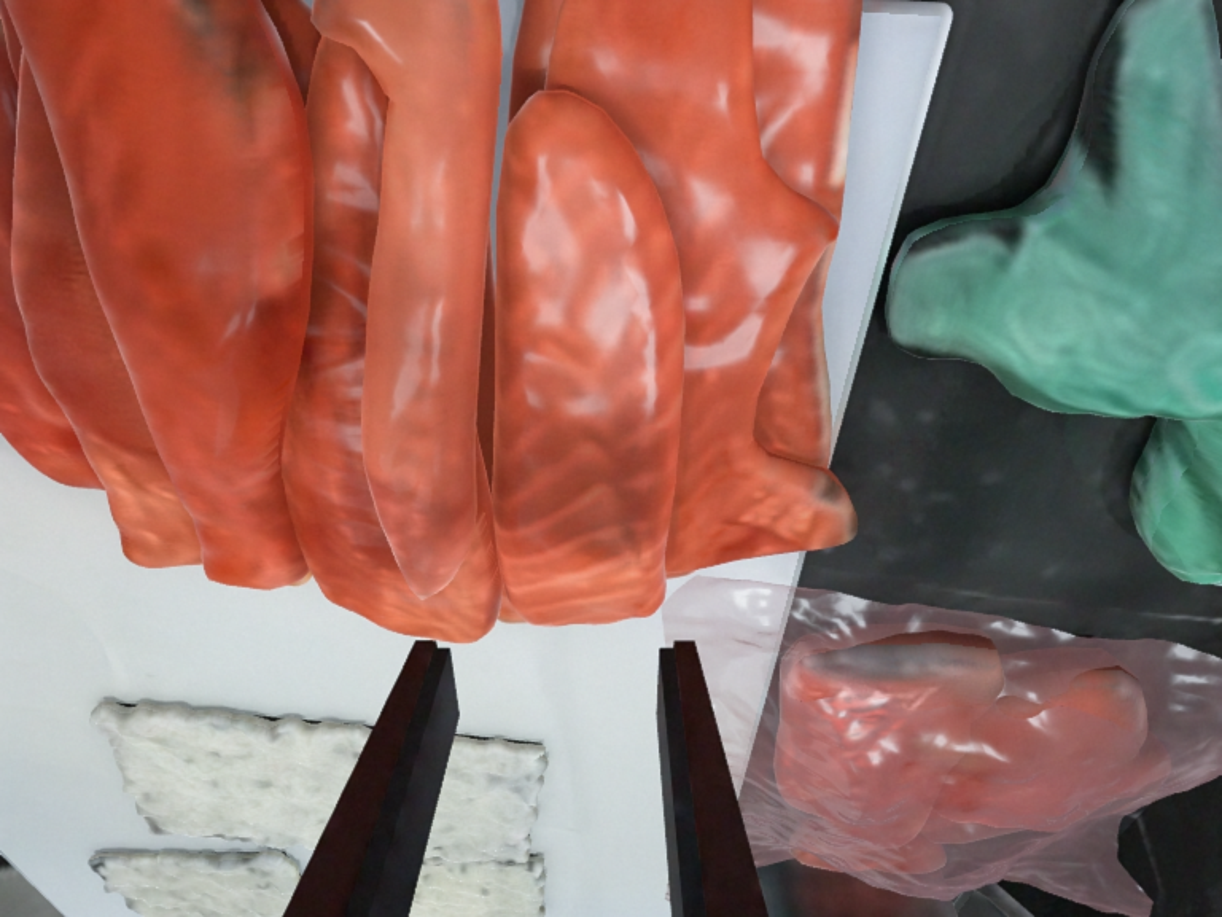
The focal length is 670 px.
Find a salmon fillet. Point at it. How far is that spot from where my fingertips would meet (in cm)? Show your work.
Where the fingertips would meet: at (556, 678), depth ≈ 13.9 cm
Salmon fillet: at (586, 311), depth ≈ 13.9 cm
Ahead = object depth - fingertip depth = 13.9 - 13.9 = 0.0 cm
Right of the fingertips ≈ 0.6 cm
Down from the fingertips ≈ -7.6 cm
Straight-line distance = √(ahead² + right² + down²) = √(0.0² + 0.6² + (-7.6)²) = 7.6 cm
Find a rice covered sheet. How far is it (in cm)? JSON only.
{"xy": [261, 782], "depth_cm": 31.1}
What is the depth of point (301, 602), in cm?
25.3
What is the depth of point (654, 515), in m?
0.17
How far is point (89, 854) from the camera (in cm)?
37.0
